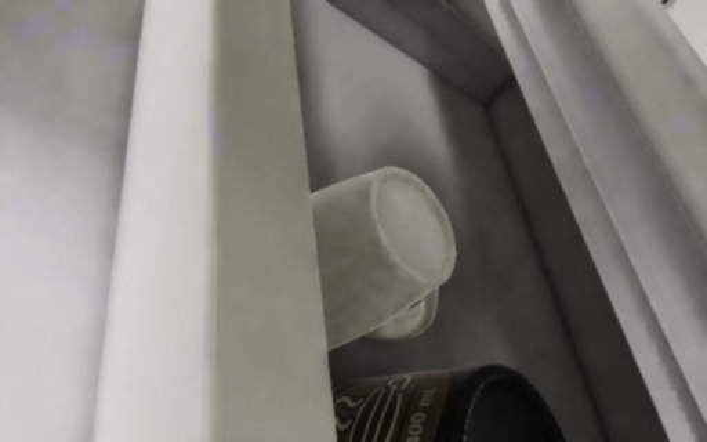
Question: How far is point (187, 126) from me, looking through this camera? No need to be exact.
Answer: 7 cm

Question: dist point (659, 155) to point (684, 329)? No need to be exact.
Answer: 7 cm

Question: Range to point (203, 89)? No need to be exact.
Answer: 6 cm

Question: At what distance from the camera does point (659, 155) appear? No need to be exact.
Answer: 15 cm

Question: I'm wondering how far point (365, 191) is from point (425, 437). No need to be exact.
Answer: 9 cm

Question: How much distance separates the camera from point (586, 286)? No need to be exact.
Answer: 42 cm

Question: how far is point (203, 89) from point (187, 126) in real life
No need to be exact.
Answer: 1 cm

